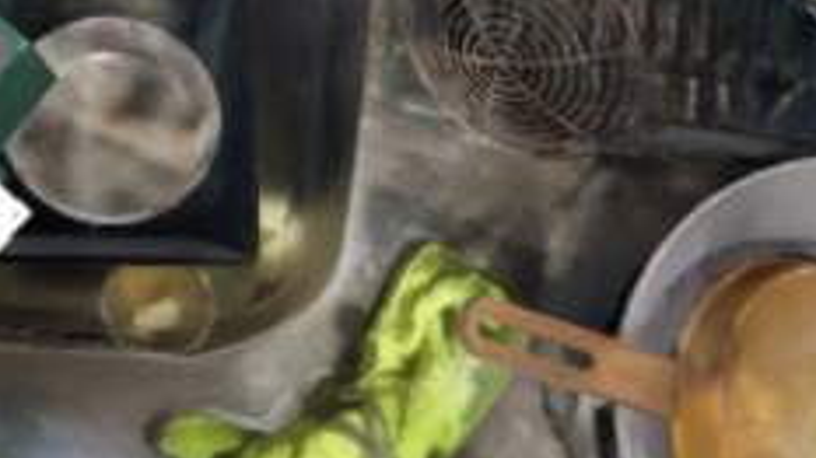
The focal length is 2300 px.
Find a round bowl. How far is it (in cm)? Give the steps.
Location: (82, 148)
Opposite edges: (88, 219), (148, 25)
Apparent size = √((148 − 88)² + (219 − 25)²) = 203 px
Real size ≈ 12.0 cm
Depth = focal length × real size / apparent size = 2300 × 12.0 / 203 = 136.0 cm
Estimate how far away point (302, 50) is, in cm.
138.1
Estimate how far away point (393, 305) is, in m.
1.182
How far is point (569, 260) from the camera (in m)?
1.224
